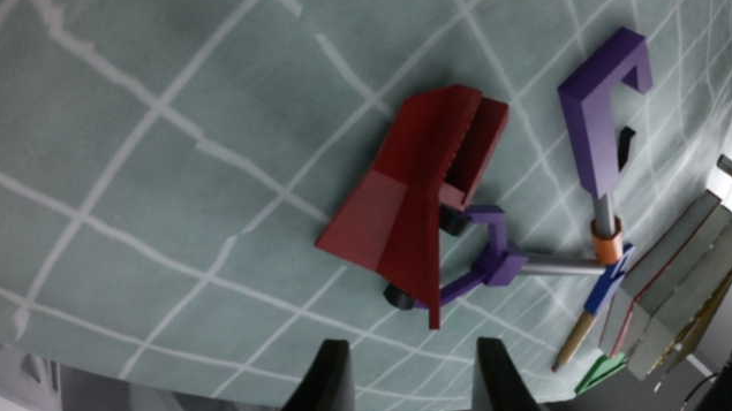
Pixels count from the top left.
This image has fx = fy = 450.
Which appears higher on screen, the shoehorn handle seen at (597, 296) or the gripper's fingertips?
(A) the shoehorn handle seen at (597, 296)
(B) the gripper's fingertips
(A) the shoehorn handle seen at (597, 296)
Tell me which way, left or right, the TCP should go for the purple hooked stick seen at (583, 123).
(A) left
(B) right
(B) right
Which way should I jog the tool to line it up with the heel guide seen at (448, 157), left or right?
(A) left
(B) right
(B) right
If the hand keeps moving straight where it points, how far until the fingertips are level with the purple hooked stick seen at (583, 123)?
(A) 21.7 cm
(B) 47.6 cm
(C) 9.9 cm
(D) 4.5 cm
(C) 9.9 cm
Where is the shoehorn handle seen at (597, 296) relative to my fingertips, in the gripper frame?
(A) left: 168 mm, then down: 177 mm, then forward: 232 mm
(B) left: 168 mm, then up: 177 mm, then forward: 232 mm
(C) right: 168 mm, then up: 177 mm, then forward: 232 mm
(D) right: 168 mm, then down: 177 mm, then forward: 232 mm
(D) right: 168 mm, then down: 177 mm, then forward: 232 mm
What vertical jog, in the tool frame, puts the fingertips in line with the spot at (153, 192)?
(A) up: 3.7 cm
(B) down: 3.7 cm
(A) up: 3.7 cm
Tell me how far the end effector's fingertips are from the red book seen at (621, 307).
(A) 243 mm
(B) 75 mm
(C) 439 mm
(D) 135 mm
(C) 439 mm
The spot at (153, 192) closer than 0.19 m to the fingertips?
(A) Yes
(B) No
(A) Yes
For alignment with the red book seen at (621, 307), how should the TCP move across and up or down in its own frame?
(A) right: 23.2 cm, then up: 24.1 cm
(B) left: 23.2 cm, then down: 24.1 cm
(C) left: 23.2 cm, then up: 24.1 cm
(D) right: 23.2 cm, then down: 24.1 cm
(D) right: 23.2 cm, then down: 24.1 cm
